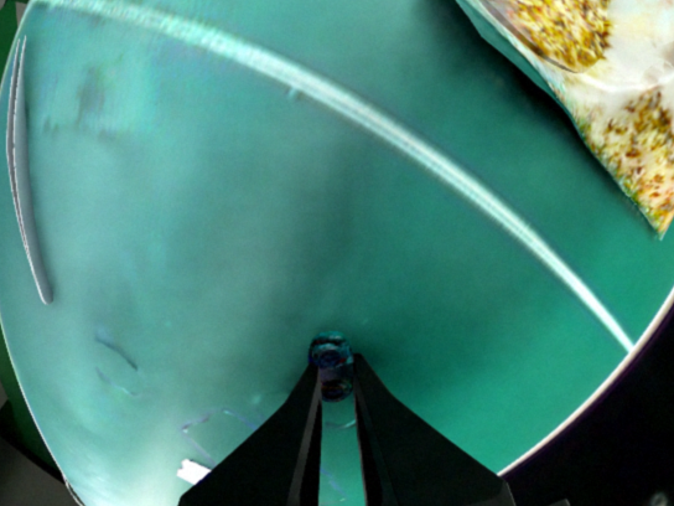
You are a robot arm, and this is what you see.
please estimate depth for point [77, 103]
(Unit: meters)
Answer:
About 0.066 meters.
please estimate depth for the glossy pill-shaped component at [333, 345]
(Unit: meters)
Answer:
About 0.097 meters.
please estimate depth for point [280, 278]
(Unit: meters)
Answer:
About 0.094 meters.
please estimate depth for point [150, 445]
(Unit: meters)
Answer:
About 0.140 meters.
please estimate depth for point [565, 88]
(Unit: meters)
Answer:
About 0.055 meters.
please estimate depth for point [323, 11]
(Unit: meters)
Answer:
About 0.063 meters.
